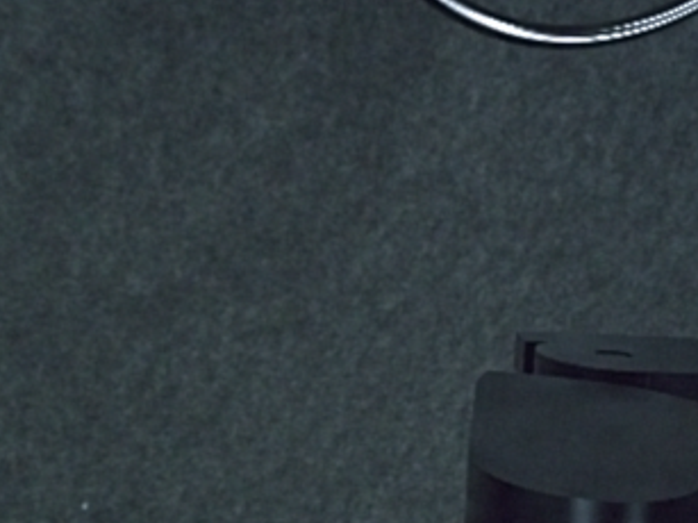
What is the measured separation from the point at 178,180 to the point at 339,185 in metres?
0.14

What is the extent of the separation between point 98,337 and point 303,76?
0.958 feet

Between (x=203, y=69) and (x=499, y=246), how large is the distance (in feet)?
1.07

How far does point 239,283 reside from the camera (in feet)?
2.77

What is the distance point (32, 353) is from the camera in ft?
2.69

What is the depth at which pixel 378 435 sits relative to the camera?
93.7 cm

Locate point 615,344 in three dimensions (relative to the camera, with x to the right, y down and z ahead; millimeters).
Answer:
(23, 7, 80)

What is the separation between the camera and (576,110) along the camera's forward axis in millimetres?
864

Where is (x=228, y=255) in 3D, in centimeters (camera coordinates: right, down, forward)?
(-10.7, -0.5, 83.1)

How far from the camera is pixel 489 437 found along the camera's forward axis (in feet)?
0.18

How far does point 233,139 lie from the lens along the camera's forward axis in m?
0.80

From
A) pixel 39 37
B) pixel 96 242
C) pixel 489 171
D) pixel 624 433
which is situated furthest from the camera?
pixel 489 171

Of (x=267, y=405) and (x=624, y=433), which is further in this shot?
(x=267, y=405)

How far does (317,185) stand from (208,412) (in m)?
0.24

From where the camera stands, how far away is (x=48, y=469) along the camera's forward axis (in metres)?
0.86

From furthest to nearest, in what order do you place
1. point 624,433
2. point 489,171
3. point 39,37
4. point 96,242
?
point 489,171, point 96,242, point 39,37, point 624,433

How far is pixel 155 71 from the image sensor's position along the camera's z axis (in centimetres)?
75.9

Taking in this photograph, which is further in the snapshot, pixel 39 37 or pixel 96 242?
pixel 96 242

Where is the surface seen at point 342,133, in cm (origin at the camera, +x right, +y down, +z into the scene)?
(-0.6, -11.3, 81.6)

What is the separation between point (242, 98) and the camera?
0.78 m

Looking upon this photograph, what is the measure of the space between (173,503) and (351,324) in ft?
0.81

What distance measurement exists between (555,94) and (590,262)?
7.05 inches
